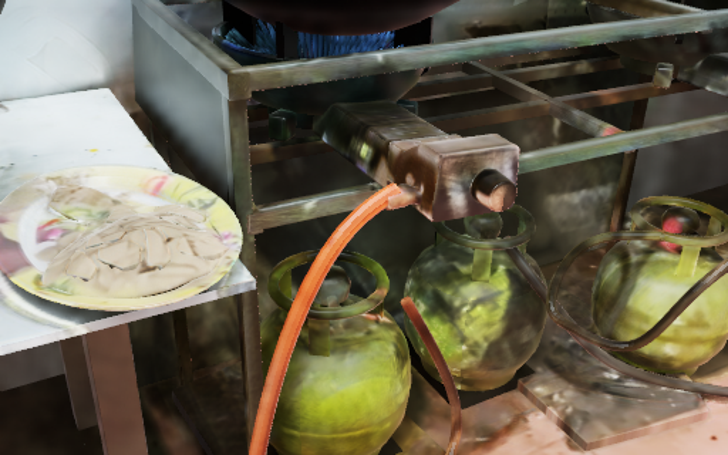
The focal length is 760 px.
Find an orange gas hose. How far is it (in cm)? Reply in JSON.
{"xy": [279, 370], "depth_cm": 74.1}
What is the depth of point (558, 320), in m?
1.224
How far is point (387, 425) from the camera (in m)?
1.143
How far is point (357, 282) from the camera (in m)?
1.566
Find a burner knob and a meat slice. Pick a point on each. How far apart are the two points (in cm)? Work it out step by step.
Burner knob: pixel (492, 186), depth ≈ 70.8 cm
Meat slice: pixel (155, 236), depth ≈ 66.3 cm
Gap in the image plane ≈ 30.4 cm
Depth gap = 70.8 − 66.3 = 4.5 cm
Distance = √(gap in the image plane² + depth gap²) = √(30.4² + 4.5²) = 30.7 cm
